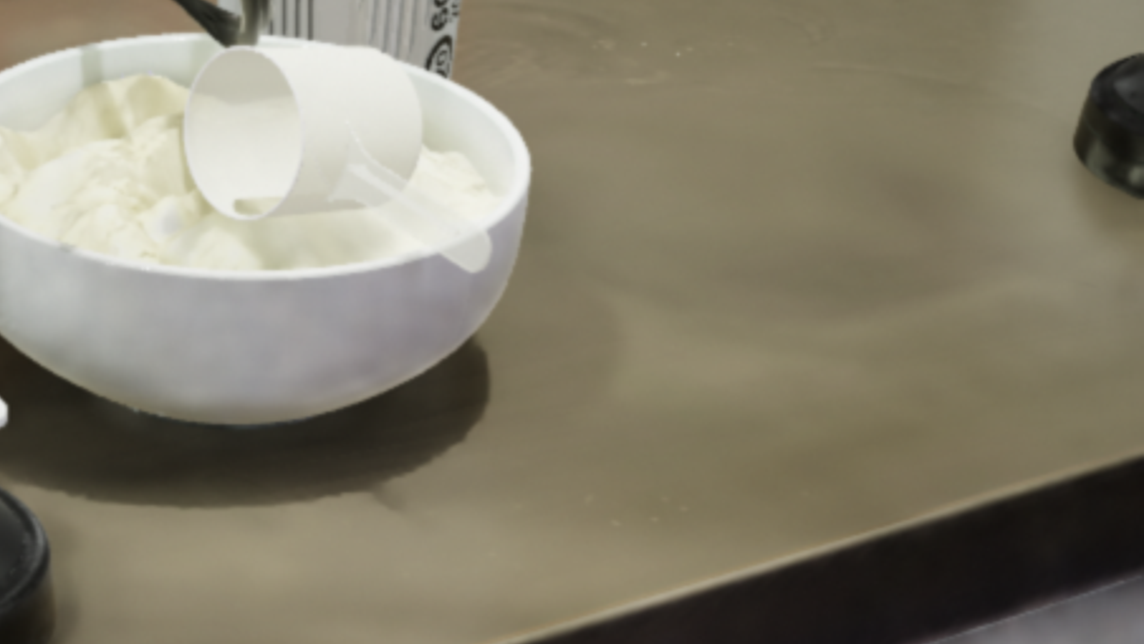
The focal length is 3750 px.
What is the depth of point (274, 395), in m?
0.994
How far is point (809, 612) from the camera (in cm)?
100.2
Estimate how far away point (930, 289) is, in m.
1.142
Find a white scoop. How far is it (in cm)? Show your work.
Pixel: (339, 145)
Endpoints: (331, 211), (367, 48)
Apparent span = sqrt((367 - 331)^2 + (211 - 48)^2) = 167 px
Real span: about 4.6 cm
Distance = focal length * real span / apparent span = 3750 * 4.6 / 167 = 103.3 cm
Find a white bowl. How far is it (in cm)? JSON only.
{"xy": [193, 319], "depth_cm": 97.6}
